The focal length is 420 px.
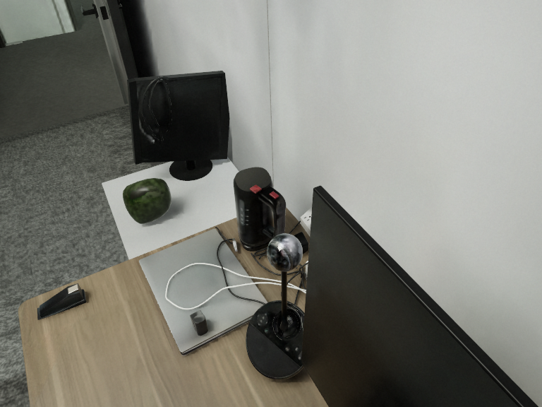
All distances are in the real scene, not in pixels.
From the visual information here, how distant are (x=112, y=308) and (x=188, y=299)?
0.605 feet

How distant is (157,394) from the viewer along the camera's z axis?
2.797 feet

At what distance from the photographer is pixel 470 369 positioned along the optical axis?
363 millimetres

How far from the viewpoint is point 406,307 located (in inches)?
16.60

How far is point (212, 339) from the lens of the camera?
0.933m

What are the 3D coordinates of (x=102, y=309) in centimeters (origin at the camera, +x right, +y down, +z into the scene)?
(-40.2, 25.4, 100.8)

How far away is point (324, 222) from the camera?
52.8 cm

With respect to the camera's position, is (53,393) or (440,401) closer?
(440,401)

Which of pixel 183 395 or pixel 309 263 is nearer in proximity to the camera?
pixel 309 263

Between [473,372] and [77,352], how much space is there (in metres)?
0.842

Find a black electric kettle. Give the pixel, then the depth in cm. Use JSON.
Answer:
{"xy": [254, 225], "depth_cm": 108.3}

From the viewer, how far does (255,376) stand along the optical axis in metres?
0.875

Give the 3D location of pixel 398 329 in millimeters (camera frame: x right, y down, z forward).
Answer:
(135, 134, 448)

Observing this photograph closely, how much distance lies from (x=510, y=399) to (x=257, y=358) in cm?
60.7

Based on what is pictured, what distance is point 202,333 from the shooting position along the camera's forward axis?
925 millimetres

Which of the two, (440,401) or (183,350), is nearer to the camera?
(440,401)

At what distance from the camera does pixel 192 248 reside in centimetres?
112.4

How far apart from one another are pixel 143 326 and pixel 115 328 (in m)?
0.064

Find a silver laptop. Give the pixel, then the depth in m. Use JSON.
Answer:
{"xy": [224, 317], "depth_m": 0.962}
